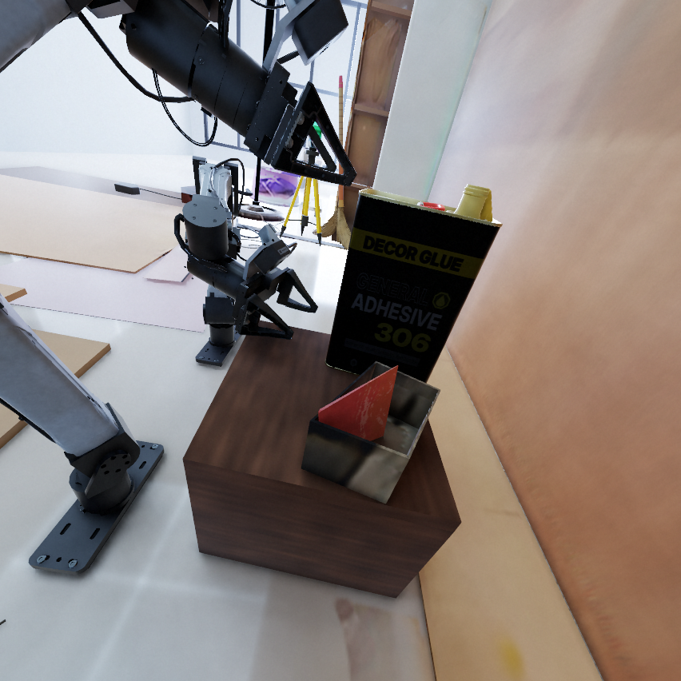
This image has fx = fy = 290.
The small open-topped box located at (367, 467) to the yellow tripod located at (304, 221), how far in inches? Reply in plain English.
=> They're about 73.2 inches apart.
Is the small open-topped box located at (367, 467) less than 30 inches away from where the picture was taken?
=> yes
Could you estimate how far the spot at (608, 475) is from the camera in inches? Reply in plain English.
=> Around 16.9 inches.
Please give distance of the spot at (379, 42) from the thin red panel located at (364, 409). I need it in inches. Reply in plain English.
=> Straight line: 82.6 inches.
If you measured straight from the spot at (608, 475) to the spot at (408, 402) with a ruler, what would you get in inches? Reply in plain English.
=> Looks like 13.2 inches.
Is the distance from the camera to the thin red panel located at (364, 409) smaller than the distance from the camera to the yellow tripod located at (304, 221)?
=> yes
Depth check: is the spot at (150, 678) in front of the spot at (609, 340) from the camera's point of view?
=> yes
